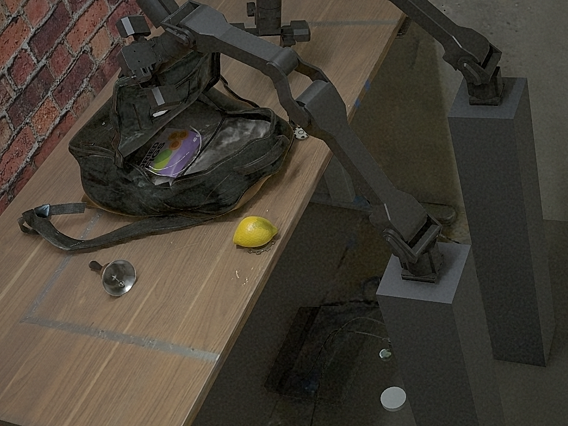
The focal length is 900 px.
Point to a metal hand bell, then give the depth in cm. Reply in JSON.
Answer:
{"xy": [116, 278], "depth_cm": 180.6}

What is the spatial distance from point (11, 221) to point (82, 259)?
0.903ft

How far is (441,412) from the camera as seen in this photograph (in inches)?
71.75

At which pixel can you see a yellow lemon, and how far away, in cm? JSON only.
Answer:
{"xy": [250, 237], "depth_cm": 175.0}

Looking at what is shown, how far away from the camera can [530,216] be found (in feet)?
6.841

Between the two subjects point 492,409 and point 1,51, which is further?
point 1,51

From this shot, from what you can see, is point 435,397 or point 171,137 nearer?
point 435,397

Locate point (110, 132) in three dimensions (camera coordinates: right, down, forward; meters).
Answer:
(-0.377, -0.175, 1.950)

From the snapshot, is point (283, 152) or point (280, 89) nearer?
point (280, 89)

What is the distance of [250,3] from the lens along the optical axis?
2068mm

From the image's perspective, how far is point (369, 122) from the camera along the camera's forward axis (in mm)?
2814

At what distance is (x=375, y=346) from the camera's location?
2634 mm

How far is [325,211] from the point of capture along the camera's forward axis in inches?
122.53

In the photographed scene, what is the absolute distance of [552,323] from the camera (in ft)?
8.066

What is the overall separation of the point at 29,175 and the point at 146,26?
66.4cm

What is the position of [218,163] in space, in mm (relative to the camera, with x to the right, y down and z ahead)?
(-133, -100, 1830)

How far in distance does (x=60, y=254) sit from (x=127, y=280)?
0.717 feet

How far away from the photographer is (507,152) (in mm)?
1929

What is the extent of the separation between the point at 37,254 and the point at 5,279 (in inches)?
3.31
